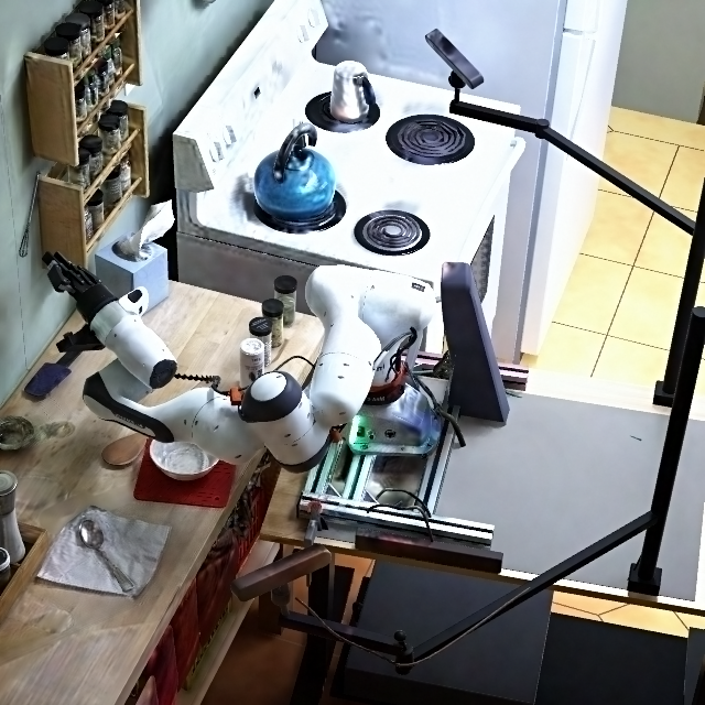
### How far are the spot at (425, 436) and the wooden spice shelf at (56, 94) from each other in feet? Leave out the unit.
3.3

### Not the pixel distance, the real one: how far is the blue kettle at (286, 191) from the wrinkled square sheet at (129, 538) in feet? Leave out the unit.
3.5

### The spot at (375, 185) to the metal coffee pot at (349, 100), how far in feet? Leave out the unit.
0.9

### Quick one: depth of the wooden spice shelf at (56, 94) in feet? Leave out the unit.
11.1

